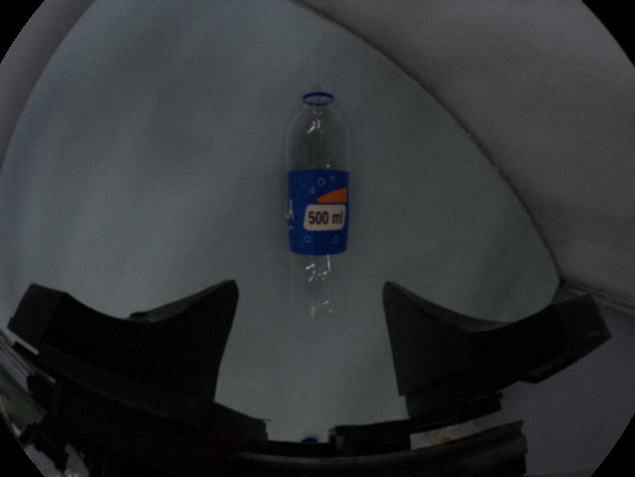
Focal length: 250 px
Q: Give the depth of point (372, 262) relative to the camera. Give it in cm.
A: around 28.7 cm
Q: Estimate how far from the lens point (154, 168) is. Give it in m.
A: around 0.220 m
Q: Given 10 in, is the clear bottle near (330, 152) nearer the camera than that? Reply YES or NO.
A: YES
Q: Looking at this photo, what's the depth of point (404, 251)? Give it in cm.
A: around 29.4 cm
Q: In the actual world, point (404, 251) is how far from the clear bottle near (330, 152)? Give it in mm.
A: around 162 mm
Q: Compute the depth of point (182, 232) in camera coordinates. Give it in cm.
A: around 23.8 cm
